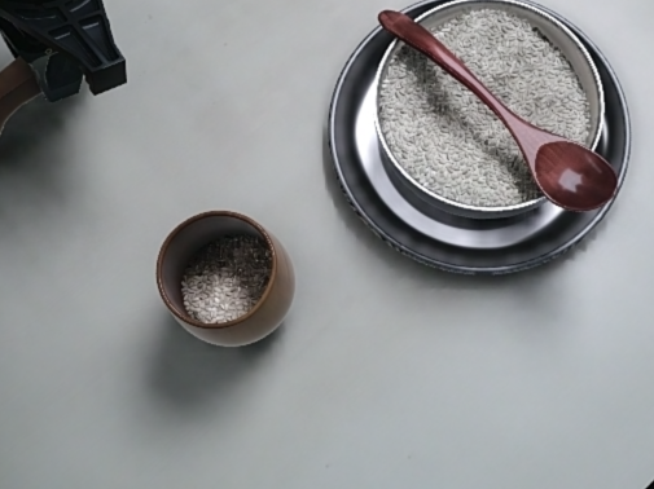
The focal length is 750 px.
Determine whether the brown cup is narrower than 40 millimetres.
nope
